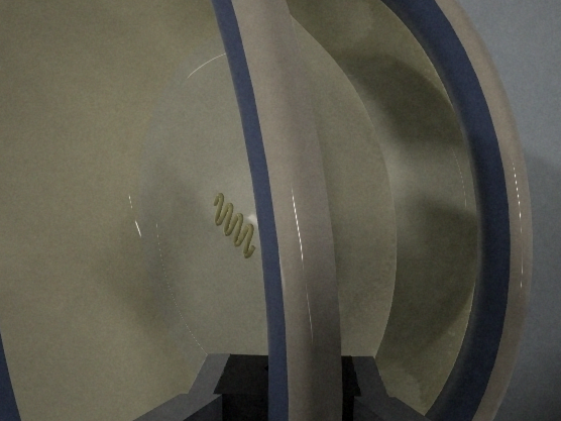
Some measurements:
Give me the depth of pixel <180, 33>. I need it in m. Digits only.
0.265

Find the depth of pixel <186, 56>. I need it in m. Digits only.
0.283

Is pixel <55, 16> more in the foreground than pixel <55, 204>? (Y/N)
Y

Depth difference? pixel <30, 374> vs. pixel <419, 401>. I need it in m. Digits only.
0.091

Estimate depth: pixel <176, 384>. I need it in m. Digits only.
0.301

What's the distance between pixel <55, 16> and pixel <176, 384> in m? Digits only.
0.270

